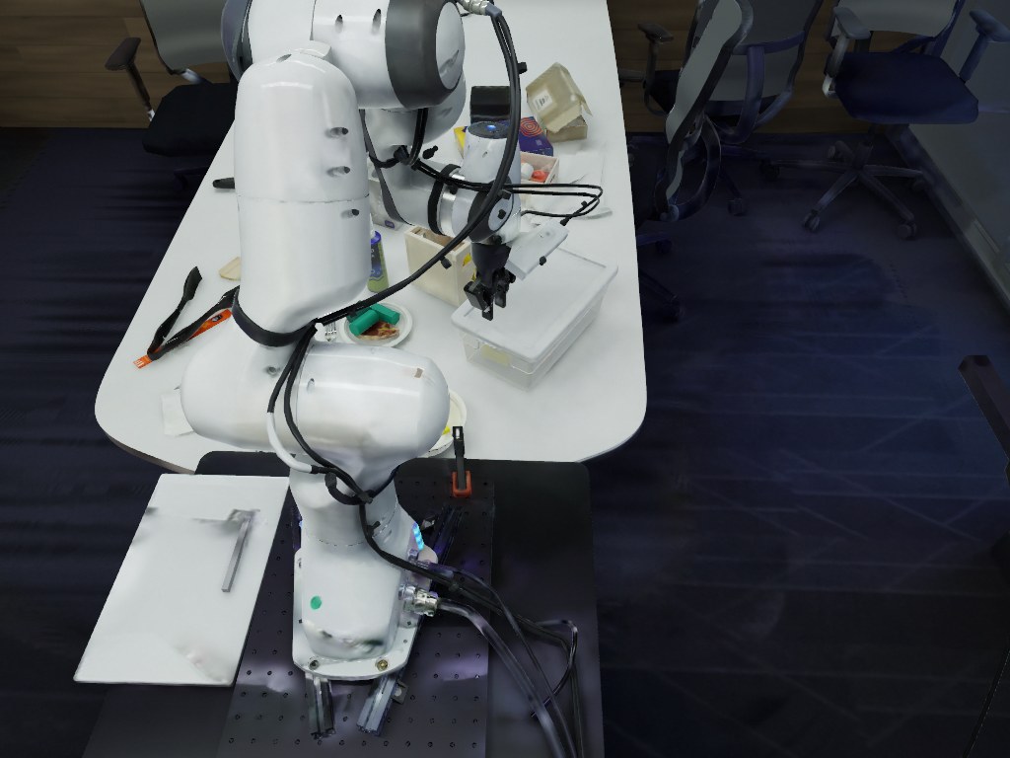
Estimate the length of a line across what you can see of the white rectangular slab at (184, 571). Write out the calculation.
Real size ≈ 29.9 cm
Endpoints: (152, 684), (212, 474)
Apparent size = √((212 − 152)² + (684 − 474)²) = 218 px
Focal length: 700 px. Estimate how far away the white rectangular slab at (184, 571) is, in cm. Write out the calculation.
Distance = focal length × real size / apparent size = 700 × 29.9 / 218 = 96.0 cm
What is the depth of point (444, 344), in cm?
145.1
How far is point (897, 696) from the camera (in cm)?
169.2
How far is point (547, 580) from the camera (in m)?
0.95
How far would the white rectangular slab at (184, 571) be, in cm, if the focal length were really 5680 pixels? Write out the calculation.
Distance = focal length × real size / apparent size = 5680 × 29.9 / 218 = 779.0 cm
